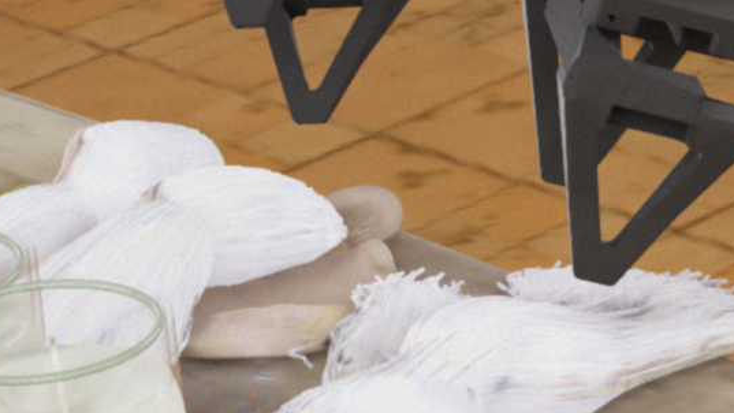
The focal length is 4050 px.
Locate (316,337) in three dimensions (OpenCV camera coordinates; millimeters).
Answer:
(-20, 52, 1607)

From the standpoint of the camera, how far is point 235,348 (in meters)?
1.603

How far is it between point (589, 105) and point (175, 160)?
42.6cm

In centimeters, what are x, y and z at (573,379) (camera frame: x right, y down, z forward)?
(7.6, 6.4, 149.2)

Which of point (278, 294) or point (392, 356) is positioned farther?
point (278, 294)

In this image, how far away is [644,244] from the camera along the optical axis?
4.454 feet

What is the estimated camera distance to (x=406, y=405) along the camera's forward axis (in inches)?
57.11

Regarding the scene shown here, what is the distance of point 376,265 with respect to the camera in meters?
1.654

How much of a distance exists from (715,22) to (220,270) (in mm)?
361

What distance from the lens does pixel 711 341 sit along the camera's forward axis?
1543 mm

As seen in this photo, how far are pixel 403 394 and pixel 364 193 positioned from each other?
26.5cm

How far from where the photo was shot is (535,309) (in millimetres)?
1488

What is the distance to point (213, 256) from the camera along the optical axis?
1628 millimetres

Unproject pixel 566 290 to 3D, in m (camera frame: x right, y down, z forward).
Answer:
(0.077, 0.032, 1.560)

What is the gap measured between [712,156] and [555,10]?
3.06 inches

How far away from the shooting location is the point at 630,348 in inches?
59.74

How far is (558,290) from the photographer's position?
1.562 metres

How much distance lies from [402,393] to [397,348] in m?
0.084

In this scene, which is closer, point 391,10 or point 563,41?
point 563,41

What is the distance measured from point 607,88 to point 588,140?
21mm

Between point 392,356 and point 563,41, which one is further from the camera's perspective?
point 392,356

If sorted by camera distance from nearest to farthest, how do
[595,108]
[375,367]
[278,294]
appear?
[595,108]
[375,367]
[278,294]

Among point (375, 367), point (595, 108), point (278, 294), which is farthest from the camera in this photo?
point (278, 294)
